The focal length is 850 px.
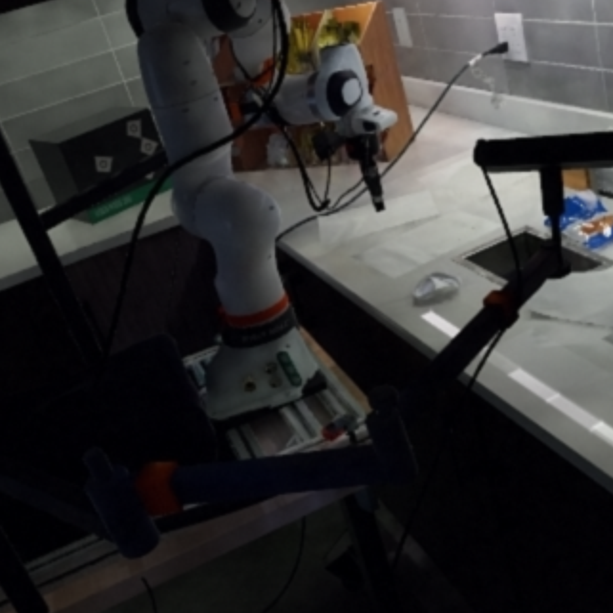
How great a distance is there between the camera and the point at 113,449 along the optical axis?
1.318 m

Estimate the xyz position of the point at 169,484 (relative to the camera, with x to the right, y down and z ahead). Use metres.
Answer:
(-0.122, 0.160, 0.779)

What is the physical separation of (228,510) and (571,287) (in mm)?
672

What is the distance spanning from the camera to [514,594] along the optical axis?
1.531 metres

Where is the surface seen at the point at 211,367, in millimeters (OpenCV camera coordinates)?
(-166, 109, 1540)

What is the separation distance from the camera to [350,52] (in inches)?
67.09

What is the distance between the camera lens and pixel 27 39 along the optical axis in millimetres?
2765

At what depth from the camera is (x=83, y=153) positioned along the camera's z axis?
2.552 metres

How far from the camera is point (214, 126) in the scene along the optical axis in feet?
4.418

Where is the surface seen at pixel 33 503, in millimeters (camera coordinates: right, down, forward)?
(-291, 212, 951)

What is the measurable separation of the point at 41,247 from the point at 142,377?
337 millimetres

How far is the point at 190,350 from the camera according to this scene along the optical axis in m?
2.661

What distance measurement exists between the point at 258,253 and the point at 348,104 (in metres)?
0.442

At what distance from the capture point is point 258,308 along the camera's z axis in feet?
4.808

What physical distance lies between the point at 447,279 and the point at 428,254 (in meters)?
0.153

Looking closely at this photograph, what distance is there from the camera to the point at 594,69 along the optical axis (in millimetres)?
1920
